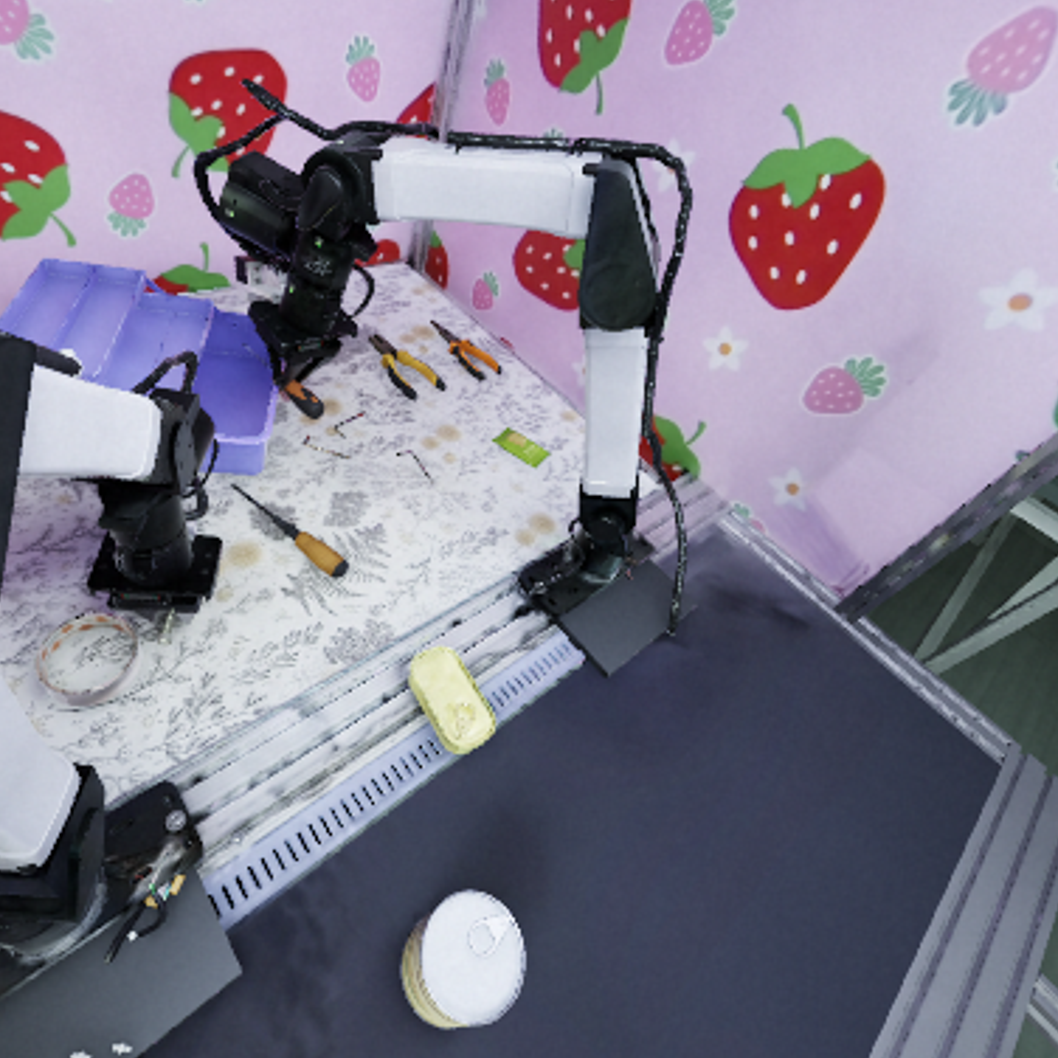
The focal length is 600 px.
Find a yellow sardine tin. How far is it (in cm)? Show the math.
Position in the image: (448, 673)
Endpoints: (424, 652), (478, 745)
Span in the image = √((478 - 424)² + (745 - 652)²) = 108 px
Real span ≈ 10.5 cm
Depth = focal length · real span / span in the image = 600 · 10.5 / 108 = 58.3 cm
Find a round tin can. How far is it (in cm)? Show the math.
Position in the image: (451, 946)
Endpoints: (403, 960), (526, 960)
Span in the image = 526 - 403 = 123 px
Real span ≈ 9.2 cm
Depth = focal length · real span / span in the image = 600 · 9.2 / 123 = 44.9 cm
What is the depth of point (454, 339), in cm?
105.3
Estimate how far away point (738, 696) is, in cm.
69.9
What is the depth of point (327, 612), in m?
0.663
